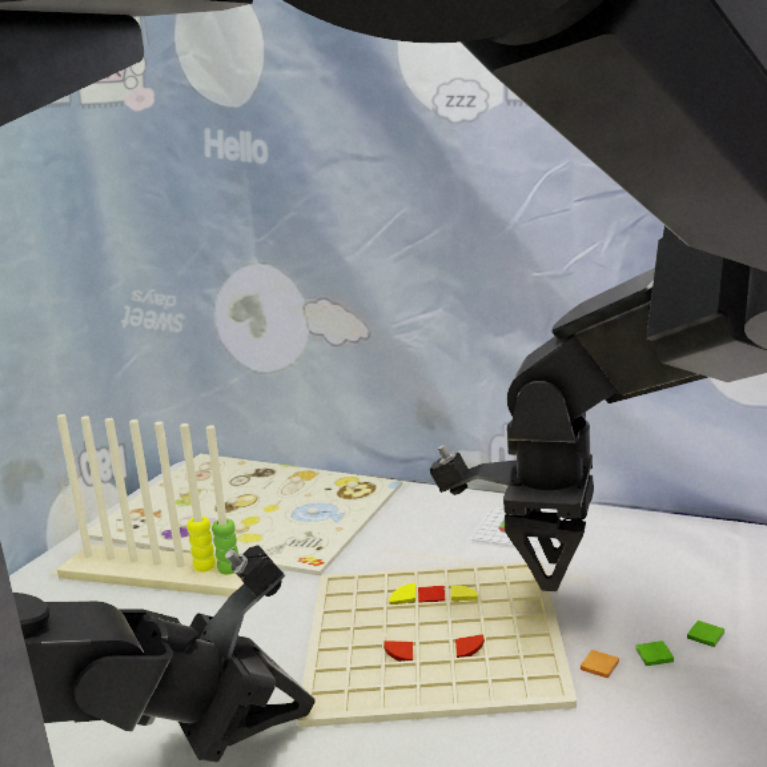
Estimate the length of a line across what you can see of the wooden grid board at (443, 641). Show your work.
Actual size ≈ 22.1 cm
Endpoints: (307, 651), (560, 633)
Size in pixels = √((560 - 307)² + (651 - 633)²) = 254 px
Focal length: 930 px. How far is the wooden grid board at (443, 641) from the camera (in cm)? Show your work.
Distance from the camera = focal length × actual size / size in pixels = 930 × 22.1 / 254 = 80.9 cm
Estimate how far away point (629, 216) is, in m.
0.95
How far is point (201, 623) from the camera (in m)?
0.70
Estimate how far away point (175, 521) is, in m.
0.93
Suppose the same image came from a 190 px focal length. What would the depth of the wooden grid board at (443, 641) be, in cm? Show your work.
Distance from the camera = focal length × actual size / size in pixels = 190 × 22.1 / 254 = 16.5 cm
